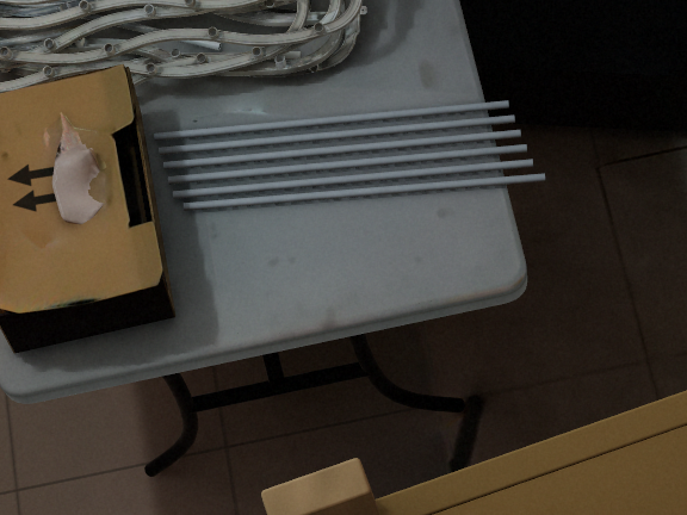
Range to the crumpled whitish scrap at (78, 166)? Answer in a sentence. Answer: It's about 2.40 meters away.
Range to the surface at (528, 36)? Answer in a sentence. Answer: It's about 3.13 meters away.
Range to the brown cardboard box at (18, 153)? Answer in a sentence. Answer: It's about 2.44 meters away.
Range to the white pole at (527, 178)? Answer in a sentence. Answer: It's about 2.49 meters away.
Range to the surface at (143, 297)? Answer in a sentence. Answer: It's about 2.40 meters away.
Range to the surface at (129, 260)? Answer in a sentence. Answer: It's about 2.36 meters away.
